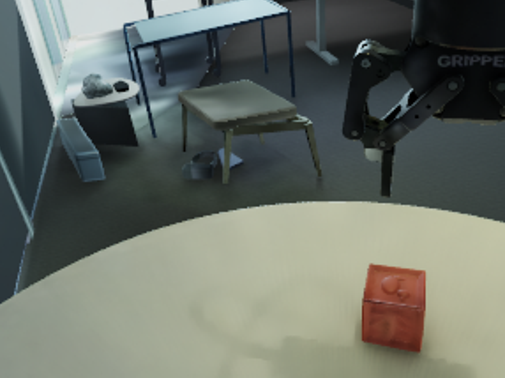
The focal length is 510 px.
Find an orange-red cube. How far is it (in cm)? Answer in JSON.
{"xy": [394, 299], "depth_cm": 46.8}
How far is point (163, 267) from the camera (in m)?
0.621
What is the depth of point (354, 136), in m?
0.335
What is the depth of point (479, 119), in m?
0.306
